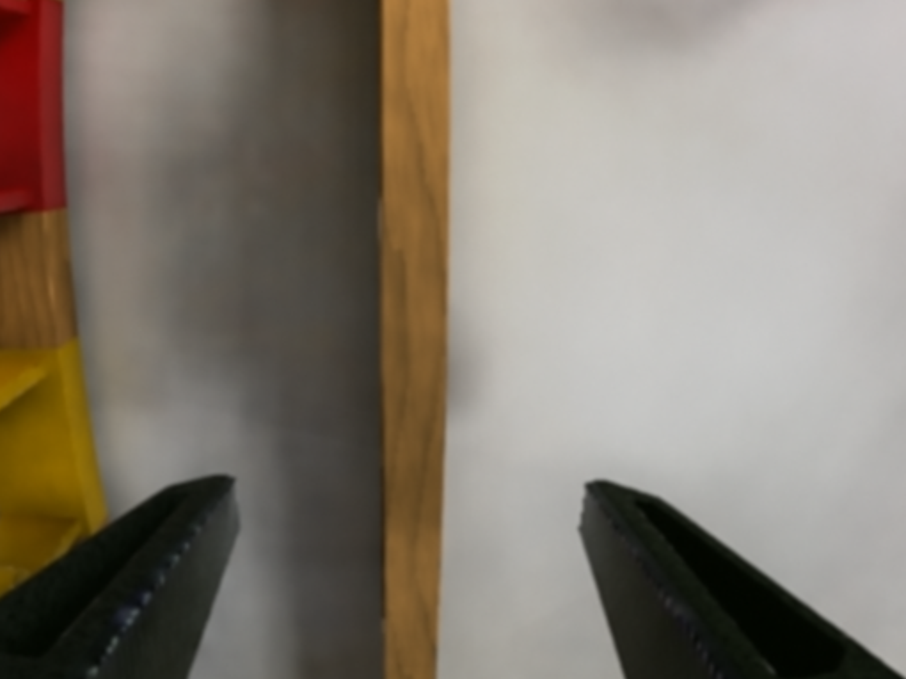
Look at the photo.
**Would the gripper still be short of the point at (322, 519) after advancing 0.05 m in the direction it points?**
no

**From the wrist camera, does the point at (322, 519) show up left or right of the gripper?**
left

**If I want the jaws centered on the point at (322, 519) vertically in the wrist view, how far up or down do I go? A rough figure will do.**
down 0.02 m

